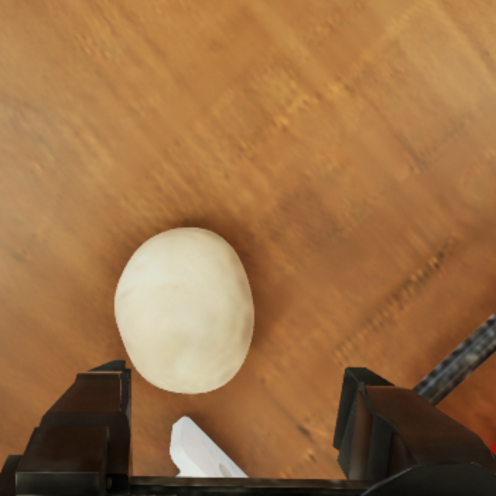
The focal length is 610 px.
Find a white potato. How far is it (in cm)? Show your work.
Position in the image: (199, 298)
Opposite edges: (159, 233), (211, 389)
Span in pixels = sqrt((211 - 159)^2 + (389 - 233)^2) = 164 px
Physical span: about 5.3 cm
Depth = focal length * physical span / span in pixels = 610 * 5.3 / 164 = 19.7 cm
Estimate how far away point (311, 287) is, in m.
0.217
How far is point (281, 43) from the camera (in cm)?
19.8
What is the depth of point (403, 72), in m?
0.200
